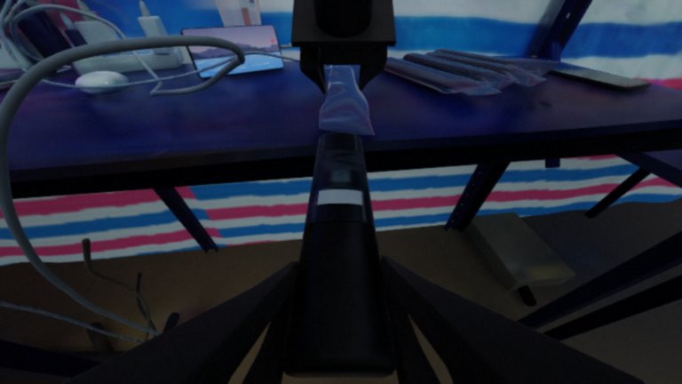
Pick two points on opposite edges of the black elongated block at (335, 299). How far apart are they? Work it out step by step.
True size ≈ 3.8 cm
Edges: (292, 299), (386, 299)
Apparent size = 386 - 292 = 94 px
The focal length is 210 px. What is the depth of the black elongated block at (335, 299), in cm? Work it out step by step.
Depth = focal length * true size / apparent size = 210 * 3.8 / 94 = 8.5 cm
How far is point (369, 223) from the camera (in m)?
0.112
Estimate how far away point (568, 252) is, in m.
0.965
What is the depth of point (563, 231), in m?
1.050
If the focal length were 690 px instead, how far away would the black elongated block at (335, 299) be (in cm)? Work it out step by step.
Depth = focal length * true size / apparent size = 690 * 3.8 / 94 = 27.9 cm
